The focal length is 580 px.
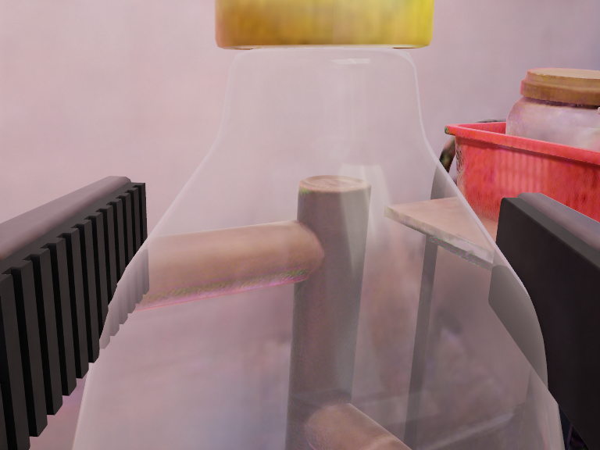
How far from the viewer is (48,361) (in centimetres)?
6.8

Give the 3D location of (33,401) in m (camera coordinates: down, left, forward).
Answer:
(0.019, 0.029, 0.064)

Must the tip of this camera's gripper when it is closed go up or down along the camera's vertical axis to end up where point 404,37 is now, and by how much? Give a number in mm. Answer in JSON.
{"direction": "up", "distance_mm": 26}

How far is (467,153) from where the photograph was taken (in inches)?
20.83

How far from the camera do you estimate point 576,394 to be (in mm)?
70

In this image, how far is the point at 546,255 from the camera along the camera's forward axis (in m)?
0.081

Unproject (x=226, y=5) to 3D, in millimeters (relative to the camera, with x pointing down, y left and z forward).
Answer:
(-29, 10, 78)

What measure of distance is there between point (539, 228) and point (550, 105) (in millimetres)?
432

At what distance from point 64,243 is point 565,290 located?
0.206 feet

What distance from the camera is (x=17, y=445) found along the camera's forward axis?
0.061 m

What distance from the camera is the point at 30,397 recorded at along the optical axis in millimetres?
64

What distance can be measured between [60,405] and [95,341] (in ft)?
0.040

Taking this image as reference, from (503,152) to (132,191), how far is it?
1.444ft

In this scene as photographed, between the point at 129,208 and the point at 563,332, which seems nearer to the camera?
the point at 563,332

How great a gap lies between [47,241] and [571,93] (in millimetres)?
470

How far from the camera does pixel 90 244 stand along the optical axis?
0.079m

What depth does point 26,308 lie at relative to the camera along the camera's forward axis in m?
0.062

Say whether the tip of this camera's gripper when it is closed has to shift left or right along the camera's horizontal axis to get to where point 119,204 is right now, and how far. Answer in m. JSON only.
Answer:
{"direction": "left", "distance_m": 0.032}

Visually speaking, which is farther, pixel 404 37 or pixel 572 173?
pixel 572 173

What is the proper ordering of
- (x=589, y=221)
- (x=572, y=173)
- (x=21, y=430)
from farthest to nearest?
(x=572, y=173) → (x=589, y=221) → (x=21, y=430)

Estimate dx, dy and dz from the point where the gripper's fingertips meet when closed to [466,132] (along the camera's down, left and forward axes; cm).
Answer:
(-8.3, -14.2, 40.0)

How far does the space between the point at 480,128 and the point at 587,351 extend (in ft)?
1.708

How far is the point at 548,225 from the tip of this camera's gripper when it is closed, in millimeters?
43

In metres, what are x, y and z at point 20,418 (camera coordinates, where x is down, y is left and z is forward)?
(0.020, 0.029, 0.062)

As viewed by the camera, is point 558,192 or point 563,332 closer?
point 563,332

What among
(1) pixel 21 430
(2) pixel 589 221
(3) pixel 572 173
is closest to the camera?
(1) pixel 21 430

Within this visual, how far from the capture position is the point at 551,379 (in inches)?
3.06
